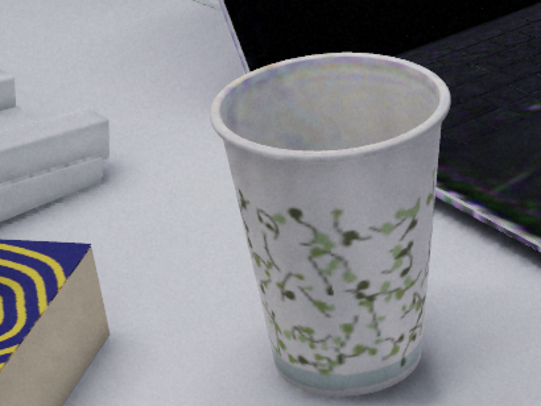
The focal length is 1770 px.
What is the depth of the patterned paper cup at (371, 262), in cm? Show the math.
Actual size ≈ 13.2 cm
Edges: (316, 54), (402, 380)
Apparent size = √((402 - 316)² + (380 - 54)²) = 337 px
Distance from the camera = focal length × actual size / apparent size = 1770 × 13.2 / 337 = 69.3 cm
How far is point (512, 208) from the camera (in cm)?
78.7
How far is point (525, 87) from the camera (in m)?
0.896
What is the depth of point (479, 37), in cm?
96.2
